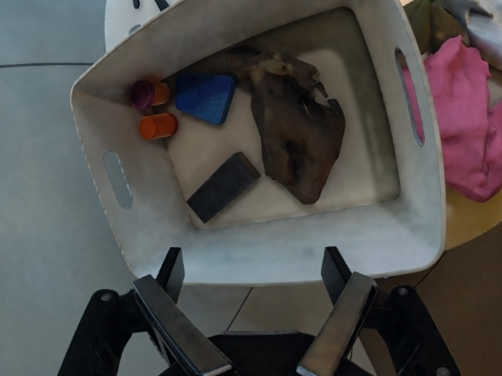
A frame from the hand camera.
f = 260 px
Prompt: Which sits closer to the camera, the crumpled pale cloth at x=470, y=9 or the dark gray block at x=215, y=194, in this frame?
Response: The crumpled pale cloth.

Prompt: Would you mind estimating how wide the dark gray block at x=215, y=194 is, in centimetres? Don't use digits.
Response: Five centimetres.

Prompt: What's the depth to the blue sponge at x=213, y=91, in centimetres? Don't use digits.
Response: Thirty-five centimetres.

